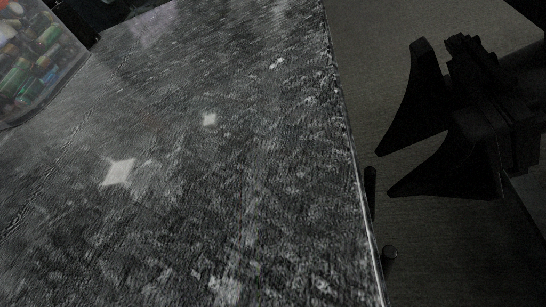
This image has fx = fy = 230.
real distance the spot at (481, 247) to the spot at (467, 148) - 888 millimetres
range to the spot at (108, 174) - 163 millimetres
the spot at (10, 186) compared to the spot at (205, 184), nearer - the spot at (205, 184)
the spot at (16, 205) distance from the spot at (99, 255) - 124 millimetres
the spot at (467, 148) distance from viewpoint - 126 millimetres
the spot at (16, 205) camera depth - 182 millimetres
